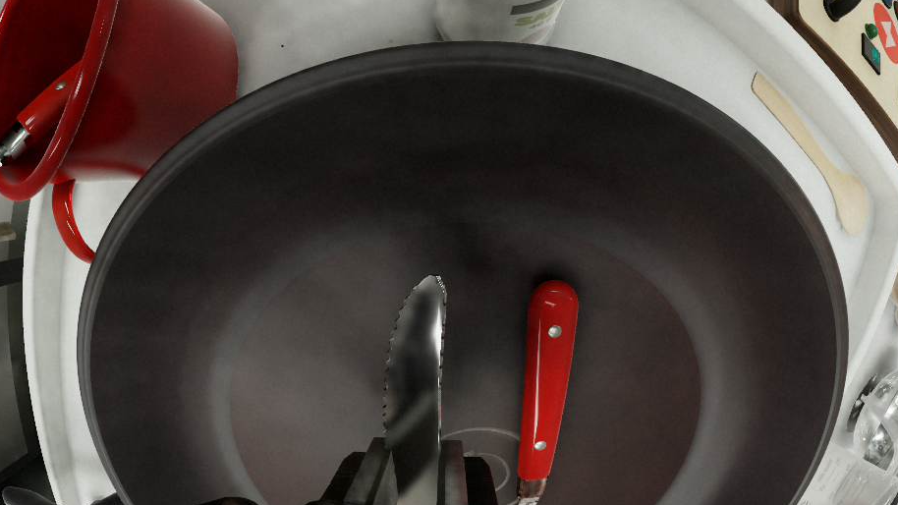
Operator: Q: lateral offset of the wooden spoon @ (844, 187) from the end effector's fingertips. [centimetres]
Robot: right by 22.8 centimeters
Operator: Q: lateral offset of the red handled utensil @ (544, 320) from the end effector's fingertips. [centimetres]
Robot: right by 4.1 centimeters
Operator: vertical offset, wrist-cam image, gripper line to the red handled utensil @ (544, 320)
[centimetres]
Robot: up by 4.3 centimeters
